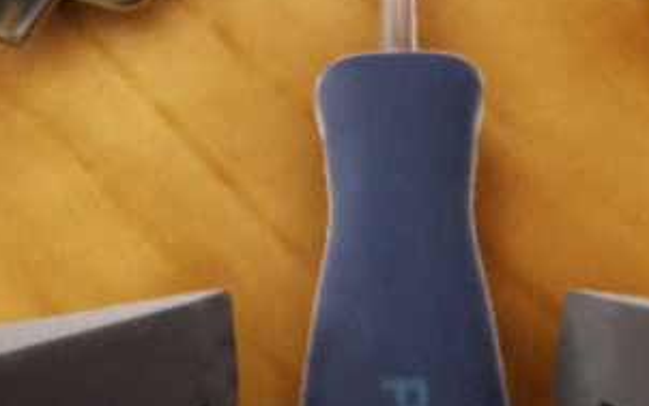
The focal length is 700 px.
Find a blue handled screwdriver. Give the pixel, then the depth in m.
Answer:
[396, 280], 0.077 m

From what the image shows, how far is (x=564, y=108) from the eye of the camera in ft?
0.361

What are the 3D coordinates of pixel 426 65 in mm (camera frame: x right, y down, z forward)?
(13, -17, 88)

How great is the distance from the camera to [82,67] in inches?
4.62

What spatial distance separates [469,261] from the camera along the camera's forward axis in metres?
0.080

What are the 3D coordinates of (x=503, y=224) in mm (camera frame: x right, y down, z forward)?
(27, 3, 103)

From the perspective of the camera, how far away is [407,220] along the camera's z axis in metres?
0.082

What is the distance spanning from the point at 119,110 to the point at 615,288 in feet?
0.261

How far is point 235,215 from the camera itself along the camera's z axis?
0.346 feet

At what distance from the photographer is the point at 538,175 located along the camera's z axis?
10.6cm

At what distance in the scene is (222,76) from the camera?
0.115 meters

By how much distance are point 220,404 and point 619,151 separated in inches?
2.82

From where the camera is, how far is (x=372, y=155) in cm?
8.6
